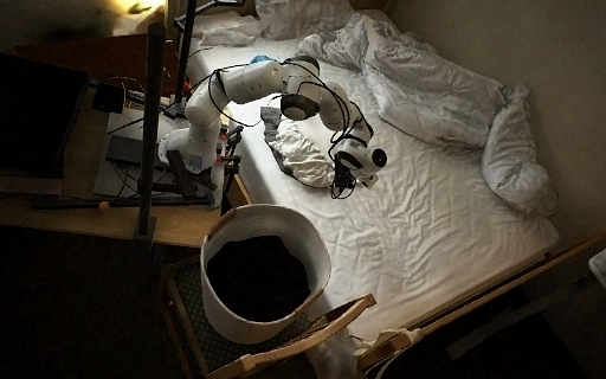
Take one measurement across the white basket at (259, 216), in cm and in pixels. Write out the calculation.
Actual size ≈ 46.7 cm
Edge pixels: (206, 313), (311, 221)
Size in the image = sqrt((311 - 206)^2 + (313 - 221)^2) = 140 px
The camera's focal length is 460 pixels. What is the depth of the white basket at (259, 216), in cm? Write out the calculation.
Distance from the camera = focal length * actual size / size in the image = 460 * 46.7 / 140 = 153.4 cm
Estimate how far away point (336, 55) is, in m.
2.612
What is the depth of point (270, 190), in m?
2.043
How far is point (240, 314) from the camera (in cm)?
149.7
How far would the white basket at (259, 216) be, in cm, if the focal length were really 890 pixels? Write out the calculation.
Distance from the camera = focal length * actual size / size in the image = 890 * 46.7 / 140 = 296.9 cm
